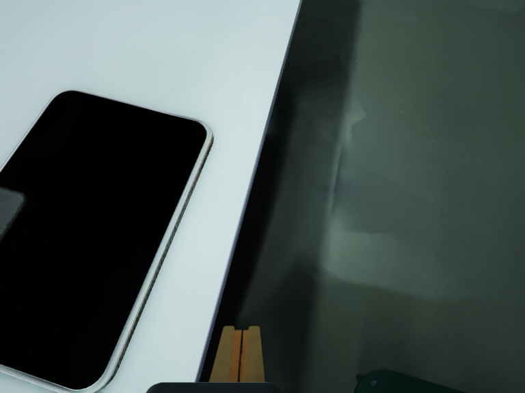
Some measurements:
After going 11 centimeters forward, am I still short of pixel (x=24, y=172)?

yes

How far laterally do the gripper fingers have to travel to be aligned with pixel (x=24, y=172)? Tell me briefly.

Best guess: 19.9 centimeters left.

Should the end effector go left or right so it's aligned with pixel (x=93, y=52)? Tell me briefly.

Left for pixel (x=93, y=52).

which direction should the robot hand go, and how much, to face pixel (x=29, y=161) straight on
Answer in a sentence.

Move 19.8 centimeters left and 2.8 centimeters up to align with pixel (x=29, y=161).

Where does pixel (x=24, y=172) lie vertically with respect to the gripper's line of approach, according to the wrist camera? Tell me briefly.

2.0 centimeters up in the tool frame.

would 7 centimeters of forward travel leave the gripper short of pixel (x=29, y=161)

yes

